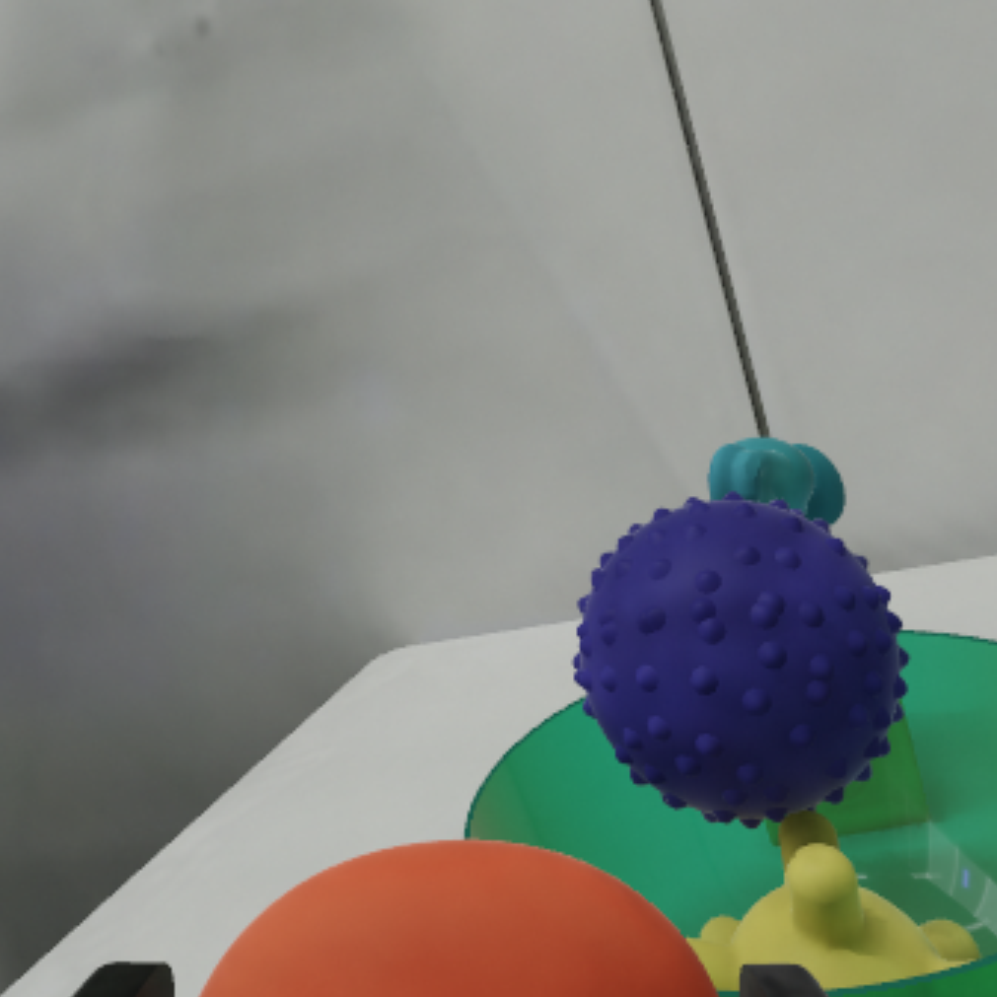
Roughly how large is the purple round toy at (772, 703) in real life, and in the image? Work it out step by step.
Physical size ≈ 8.0 cm
Opposite edges: (648, 523), (840, 802)
Size in the image = √((840 - 648)² + (802 - 523)²) = 339 px
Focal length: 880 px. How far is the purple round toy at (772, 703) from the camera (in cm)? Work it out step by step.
Depth = focal length × physical size / size in the image = 880 × 8.0 / 339 = 20.8 cm
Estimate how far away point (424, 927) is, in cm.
7.9
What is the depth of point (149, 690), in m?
0.768
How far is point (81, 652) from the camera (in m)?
0.787
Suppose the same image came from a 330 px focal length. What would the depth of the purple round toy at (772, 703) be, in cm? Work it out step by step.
Depth = focal length × physical size / size in the image = 330 × 8.0 / 339 = 7.8 cm
